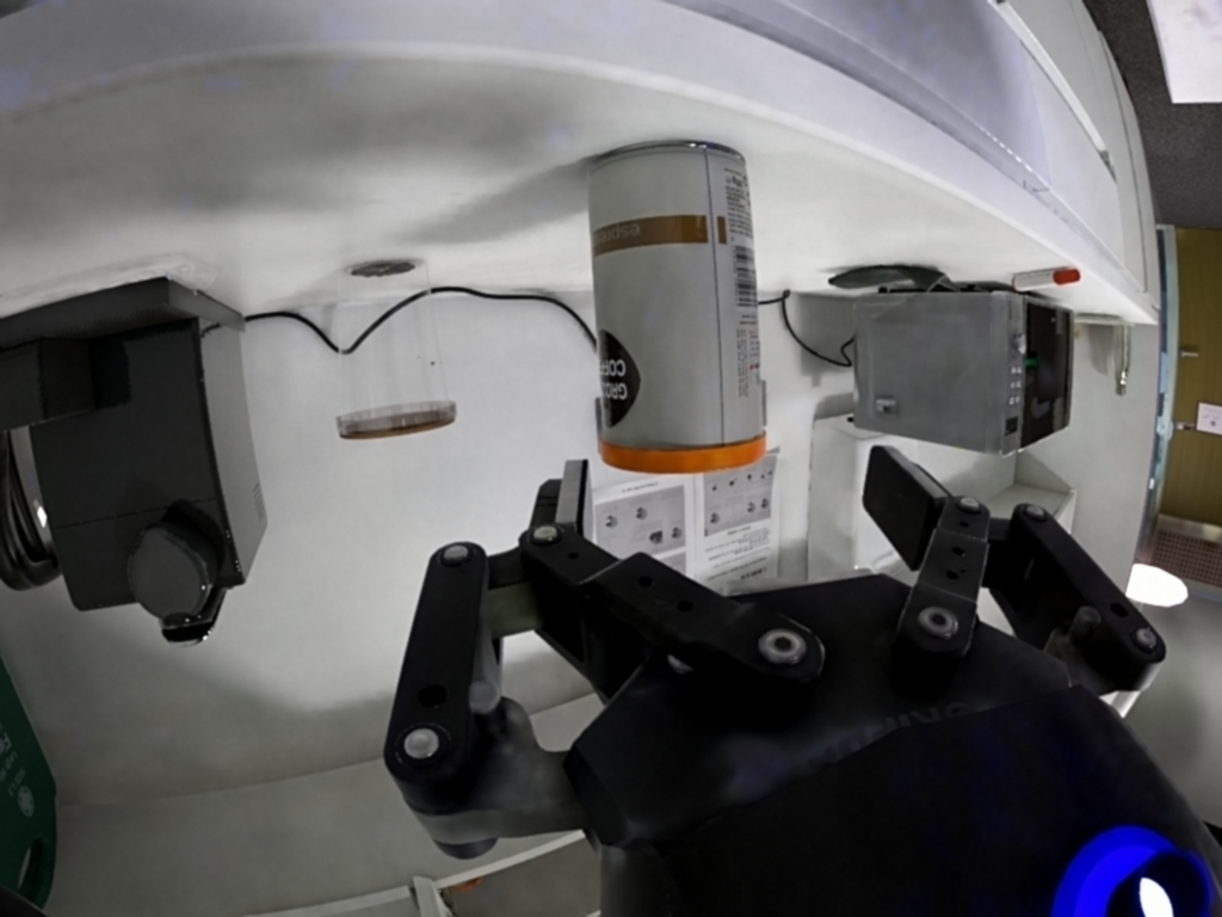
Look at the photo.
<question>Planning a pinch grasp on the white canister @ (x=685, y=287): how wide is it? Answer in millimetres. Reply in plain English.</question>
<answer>Close to 68 millimetres.</answer>
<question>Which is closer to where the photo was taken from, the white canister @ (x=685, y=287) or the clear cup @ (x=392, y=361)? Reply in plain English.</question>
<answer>The nearer one is the white canister.</answer>
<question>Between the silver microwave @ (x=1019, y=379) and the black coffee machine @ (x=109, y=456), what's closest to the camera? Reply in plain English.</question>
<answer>The black coffee machine is closer to the camera.</answer>
